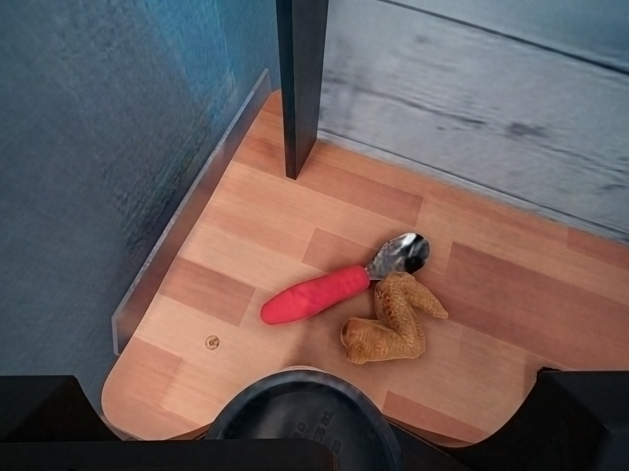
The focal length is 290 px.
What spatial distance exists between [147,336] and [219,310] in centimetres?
4.9

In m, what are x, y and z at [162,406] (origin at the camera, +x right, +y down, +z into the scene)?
(-0.095, 0.107, 0.183)

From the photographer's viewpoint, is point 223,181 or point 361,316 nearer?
point 361,316

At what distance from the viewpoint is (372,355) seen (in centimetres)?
17.8

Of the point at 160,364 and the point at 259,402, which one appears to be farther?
the point at 160,364

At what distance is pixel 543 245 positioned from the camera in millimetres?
232

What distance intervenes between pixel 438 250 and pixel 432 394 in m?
0.10

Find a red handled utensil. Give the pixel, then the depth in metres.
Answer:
[401, 260], 0.220 metres

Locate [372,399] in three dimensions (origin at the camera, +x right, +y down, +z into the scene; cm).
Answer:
(3.7, 10.6, 19.0)

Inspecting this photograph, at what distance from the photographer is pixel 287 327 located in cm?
20.2

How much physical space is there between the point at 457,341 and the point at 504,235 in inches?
3.70

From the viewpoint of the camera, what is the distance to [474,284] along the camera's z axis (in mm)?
219

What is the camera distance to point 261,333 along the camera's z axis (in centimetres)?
20.0

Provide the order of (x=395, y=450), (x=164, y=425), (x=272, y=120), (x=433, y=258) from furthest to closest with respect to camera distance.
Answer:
(x=272, y=120)
(x=433, y=258)
(x=164, y=425)
(x=395, y=450)

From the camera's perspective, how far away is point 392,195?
0.788 feet

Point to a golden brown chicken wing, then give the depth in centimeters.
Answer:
[373, 336], 17.8 centimeters

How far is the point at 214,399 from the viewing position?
7.31 inches

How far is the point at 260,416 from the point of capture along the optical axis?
0.10m

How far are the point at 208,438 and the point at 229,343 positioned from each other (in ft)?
0.36
